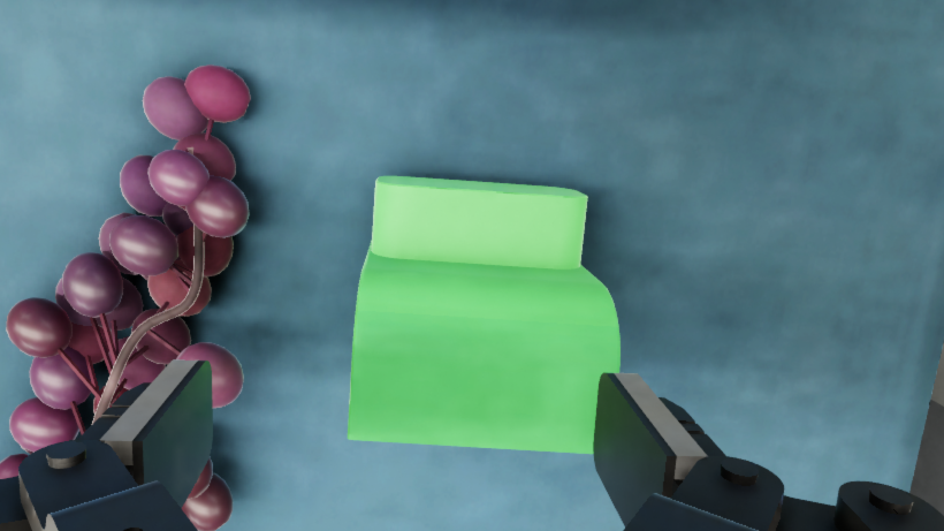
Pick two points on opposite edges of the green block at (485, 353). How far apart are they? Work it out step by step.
Real size ≈ 6.9 cm
Opposite edges: (480, 447), (496, 183)
Size in pixels = √((496 - 480)² + (447 - 183)²) = 264 px
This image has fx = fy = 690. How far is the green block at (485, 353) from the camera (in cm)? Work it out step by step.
Distance = focal length · real size / size in pixels = 690 · 6.9 / 264 = 18.0 cm
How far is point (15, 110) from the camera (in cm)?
21.1
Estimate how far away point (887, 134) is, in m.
0.216
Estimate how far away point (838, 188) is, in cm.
21.9
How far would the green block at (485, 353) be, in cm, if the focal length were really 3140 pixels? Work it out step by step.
Distance = focal length · real size / size in pixels = 3140 · 6.9 / 264 = 82.1 cm
